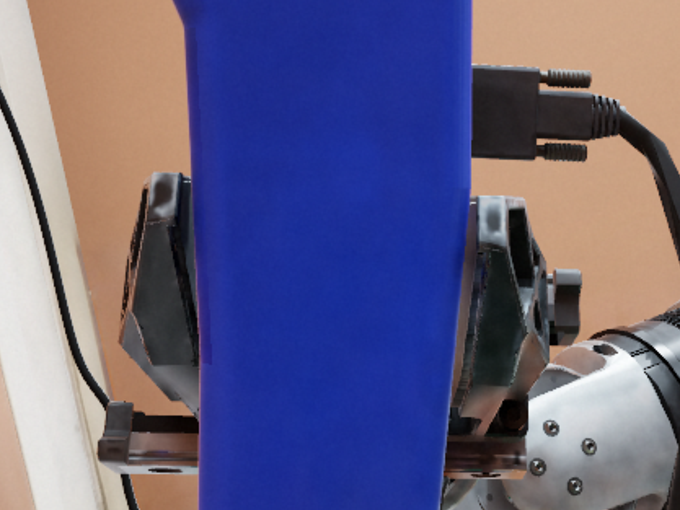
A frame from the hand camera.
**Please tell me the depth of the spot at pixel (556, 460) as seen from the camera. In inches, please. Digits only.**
11.4

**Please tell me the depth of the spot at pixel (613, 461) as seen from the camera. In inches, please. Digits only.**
11.6

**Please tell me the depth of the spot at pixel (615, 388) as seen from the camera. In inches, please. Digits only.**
11.9

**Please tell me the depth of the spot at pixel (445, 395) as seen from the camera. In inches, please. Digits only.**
5.2

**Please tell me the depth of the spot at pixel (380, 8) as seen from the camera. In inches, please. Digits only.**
5.0

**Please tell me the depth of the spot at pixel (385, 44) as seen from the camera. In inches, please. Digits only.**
5.0

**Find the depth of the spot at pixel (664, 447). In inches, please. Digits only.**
11.8

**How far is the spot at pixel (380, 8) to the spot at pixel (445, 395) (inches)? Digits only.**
1.9

